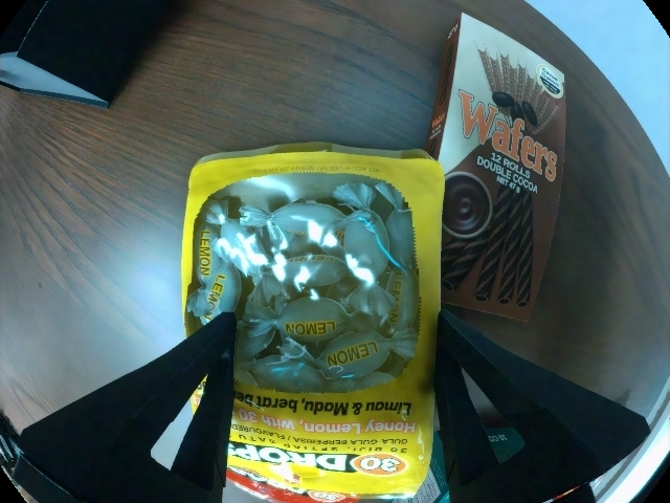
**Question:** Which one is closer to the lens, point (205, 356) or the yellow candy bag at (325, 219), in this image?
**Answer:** point (205, 356)

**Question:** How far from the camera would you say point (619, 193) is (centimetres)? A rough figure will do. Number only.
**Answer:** 13

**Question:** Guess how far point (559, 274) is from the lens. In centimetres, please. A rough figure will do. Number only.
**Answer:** 14

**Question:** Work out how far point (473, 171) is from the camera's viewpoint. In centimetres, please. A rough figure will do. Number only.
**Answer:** 10

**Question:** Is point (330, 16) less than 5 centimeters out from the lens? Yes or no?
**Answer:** No

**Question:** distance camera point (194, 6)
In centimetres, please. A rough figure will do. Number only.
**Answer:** 11

